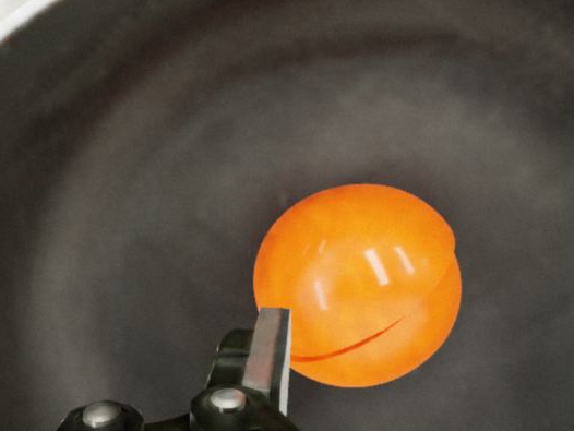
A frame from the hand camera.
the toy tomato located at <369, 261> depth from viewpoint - 18.2cm
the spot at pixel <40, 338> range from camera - 23.7cm
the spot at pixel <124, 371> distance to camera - 25.0cm
